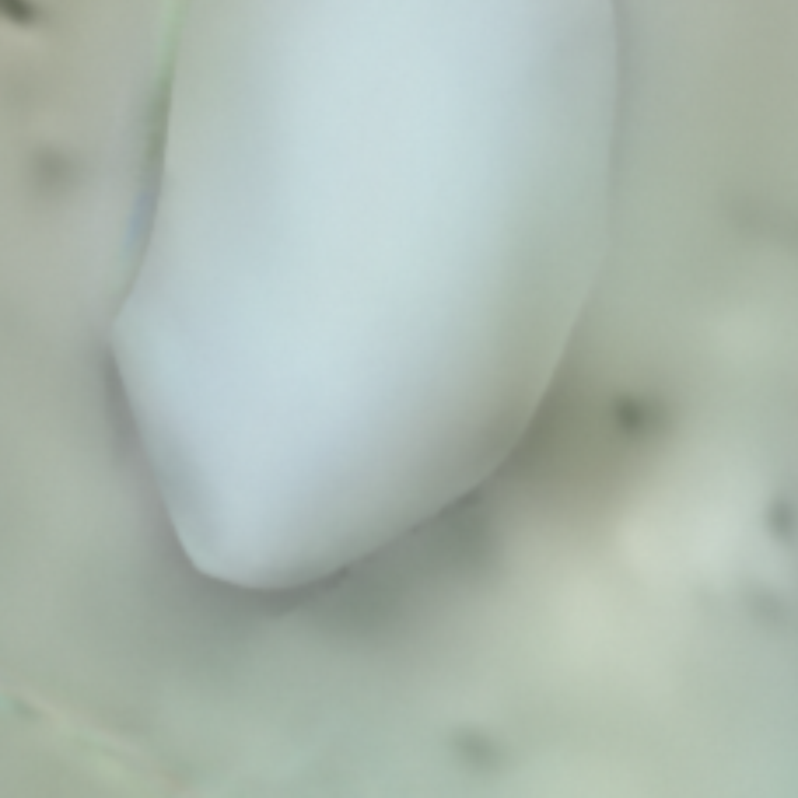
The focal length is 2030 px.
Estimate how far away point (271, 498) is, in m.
0.500
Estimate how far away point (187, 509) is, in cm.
50.4
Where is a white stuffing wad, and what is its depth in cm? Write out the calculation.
Location: (274, 411)
Opposite edges: (168, 143), (604, 249)
Span in pixels = √((604 - 168)² + (249 - 143)²) = 449 px
Real span ≈ 12.2 cm
Depth = focal length × real span / span in pixels = 2030 × 12.2 / 449 = 55.2 cm
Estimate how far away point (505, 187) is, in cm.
55.3
